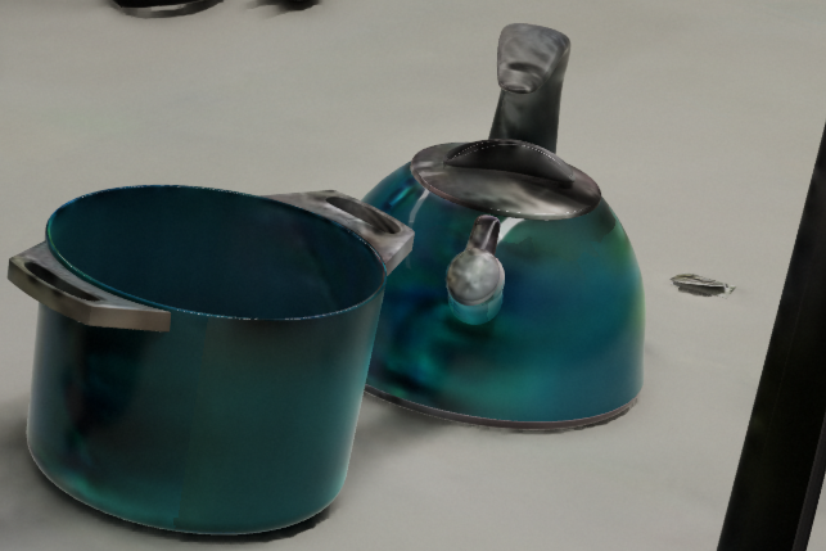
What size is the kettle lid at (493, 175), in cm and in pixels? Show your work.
Physical span ~ 7.0 cm
Opposite edges: (411, 161), (600, 193)
Span in pixels = sqrt((600 - 411)**2 + (193 - 161)**2) = 192 px
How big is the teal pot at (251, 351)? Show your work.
Physical span ~ 10.8 cm
Opposite edges: (33, 354), (368, 365)
Span in pixels = sqrt((368 - 33)**2 + (365 - 354)**2) = 335 px
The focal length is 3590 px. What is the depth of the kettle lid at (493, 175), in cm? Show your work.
Distance = focal length * physical span / span in pixels = 3590 * 7.0 / 192 = 130.9 cm
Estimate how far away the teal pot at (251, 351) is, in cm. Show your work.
Distance = focal length * physical span / span in pixels = 3590 * 10.8 / 335 = 115.7 cm
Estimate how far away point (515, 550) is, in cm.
119.1
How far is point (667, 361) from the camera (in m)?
1.363
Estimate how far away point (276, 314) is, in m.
1.234
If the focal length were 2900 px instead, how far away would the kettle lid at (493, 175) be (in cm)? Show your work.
Distance = focal length * physical span / span in pixels = 2900 * 7.0 / 192 = 105.7 cm
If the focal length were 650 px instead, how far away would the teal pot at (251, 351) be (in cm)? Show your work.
Distance = focal length * physical span / span in pixels = 650 * 10.8 / 335 = 21.0 cm
